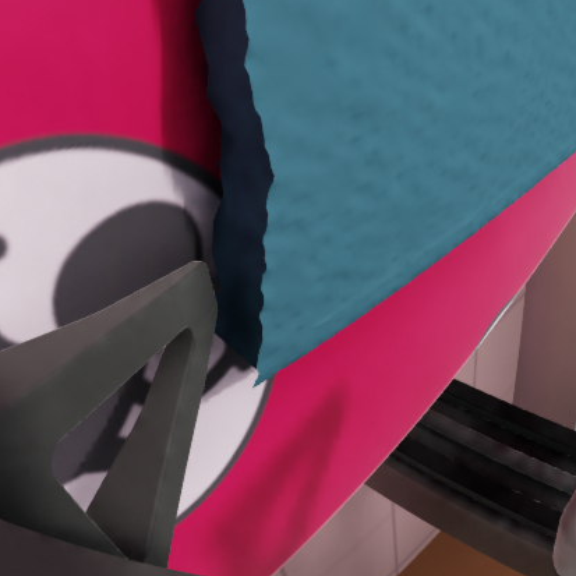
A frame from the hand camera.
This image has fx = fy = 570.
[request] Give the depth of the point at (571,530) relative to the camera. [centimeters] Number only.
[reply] 25.0
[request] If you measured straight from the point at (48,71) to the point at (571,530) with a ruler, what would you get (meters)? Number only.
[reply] 0.294
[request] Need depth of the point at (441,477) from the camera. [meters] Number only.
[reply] 0.415
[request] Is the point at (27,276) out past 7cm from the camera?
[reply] yes
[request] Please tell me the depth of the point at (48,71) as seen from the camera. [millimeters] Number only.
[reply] 96
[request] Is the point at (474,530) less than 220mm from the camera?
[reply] no
